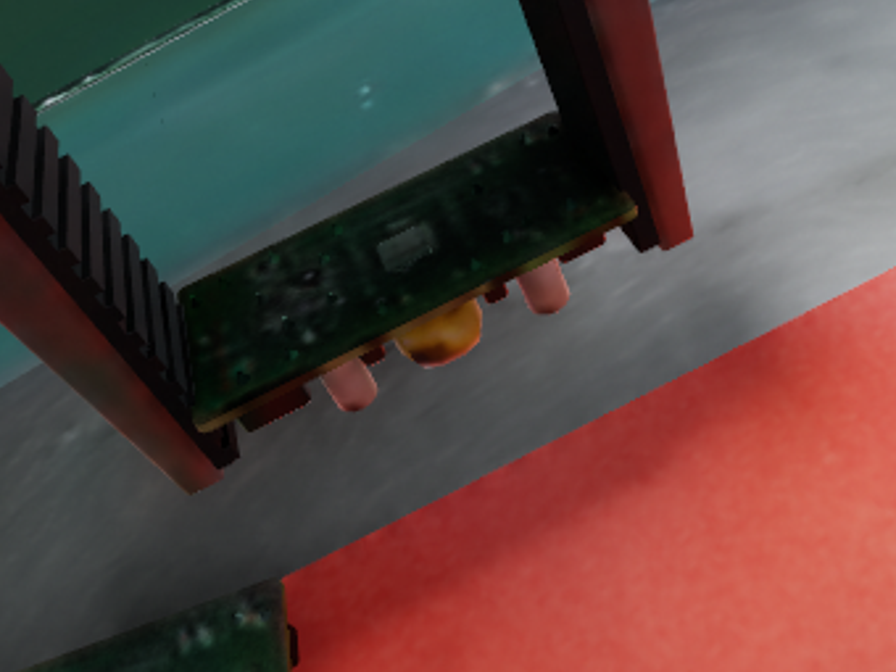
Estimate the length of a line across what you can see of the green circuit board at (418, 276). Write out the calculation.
True span ≈ 5.6 cm
Opposite edges: (195, 384), (613, 184)
Span in pixels = √((613 − 195)² + (384 − 184)²) = 463 px
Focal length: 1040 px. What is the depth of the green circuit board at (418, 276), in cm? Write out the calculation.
Distance = focal length × true span / span in pixels = 1040 × 5.6 / 463 = 12.6 cm
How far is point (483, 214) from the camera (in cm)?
13.3
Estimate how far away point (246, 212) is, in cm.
22.2
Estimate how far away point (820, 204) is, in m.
0.190
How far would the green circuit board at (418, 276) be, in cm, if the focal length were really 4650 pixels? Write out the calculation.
Distance = focal length × true span / span in pixels = 4650 × 5.6 / 463 = 56.2 cm
